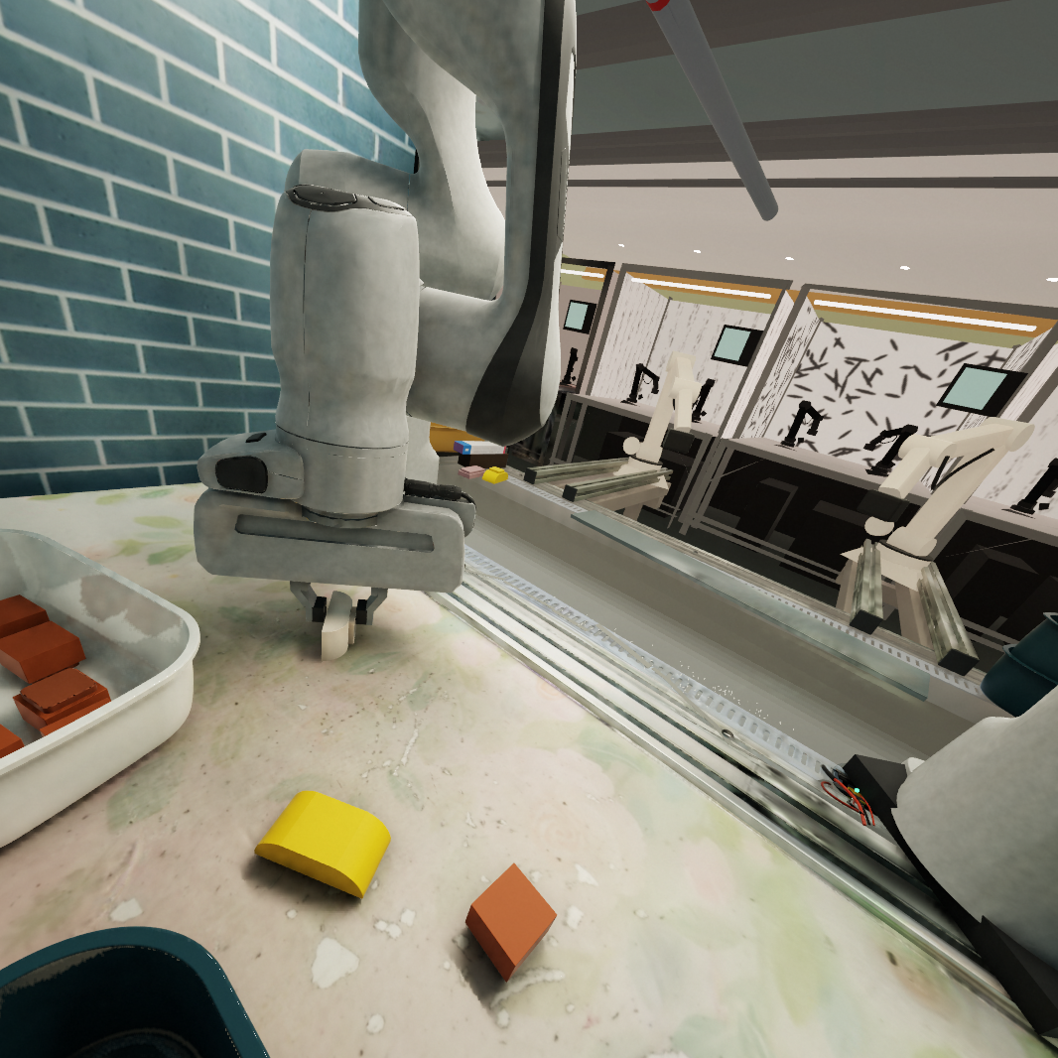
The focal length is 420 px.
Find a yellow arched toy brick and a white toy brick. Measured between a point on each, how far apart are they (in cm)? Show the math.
Yellow arched toy brick: pixel (346, 835), depth ≈ 22.7 cm
White toy brick: pixel (343, 629), depth ≈ 36.2 cm
Gap in the image plane ≈ 10.8 cm
Depth gap = 36.2 − 22.7 = 13.5 cm
Distance = √(gap in the image plane² + depth gap²) = √(10.8² + 13.5²) = 17.3 cm
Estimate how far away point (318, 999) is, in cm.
18.9
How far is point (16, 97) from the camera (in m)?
0.408
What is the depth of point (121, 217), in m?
0.491
